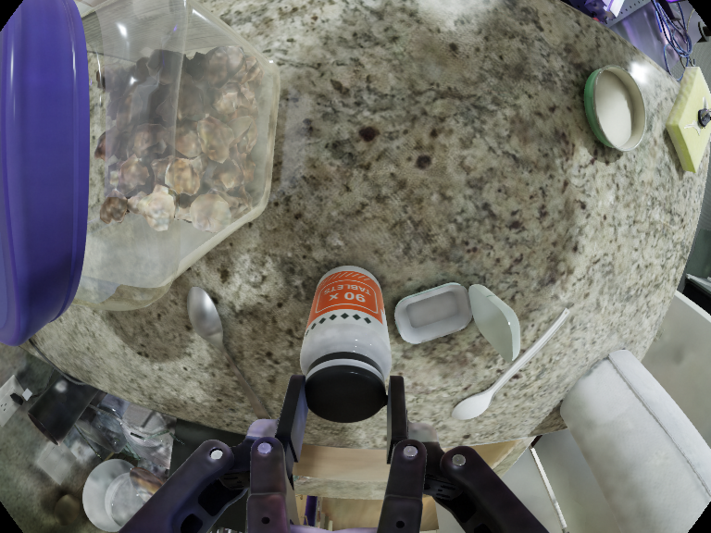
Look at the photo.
(1) Would the metal spoon @ column 199, row 305 be more than 20 in from the camera in this shot?
Solution: No
(2) What's the depth of the white plastic spoon @ column 470, row 405 in this frame? Round it.
Solution: 10 in
(3) What's the range from the camera to the spot at pixel column 511, row 97? Round it.
Solution: 6 in
